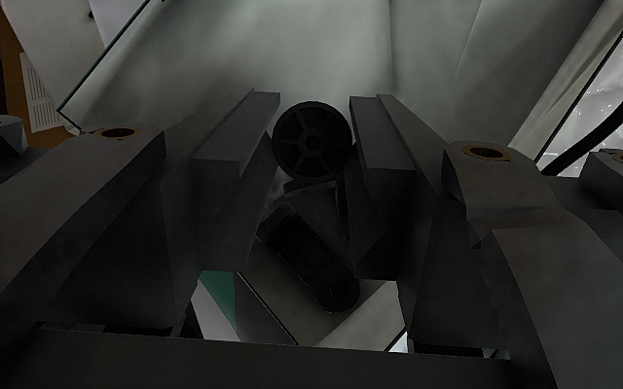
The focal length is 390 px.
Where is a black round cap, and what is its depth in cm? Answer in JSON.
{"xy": [317, 126], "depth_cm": 11.5}
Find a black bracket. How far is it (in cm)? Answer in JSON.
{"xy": [331, 269], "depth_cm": 29.7}
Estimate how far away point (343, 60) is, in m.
0.261
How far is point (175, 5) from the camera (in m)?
0.166
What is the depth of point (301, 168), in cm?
11.7
